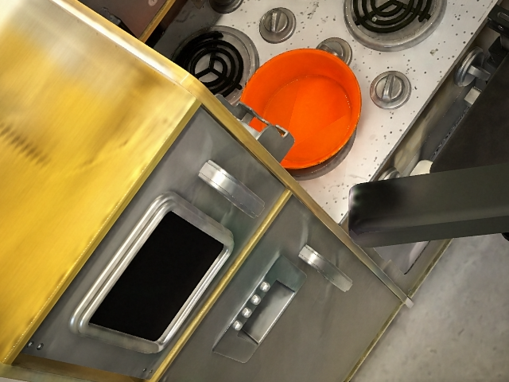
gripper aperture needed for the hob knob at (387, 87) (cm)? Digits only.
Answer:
3.5
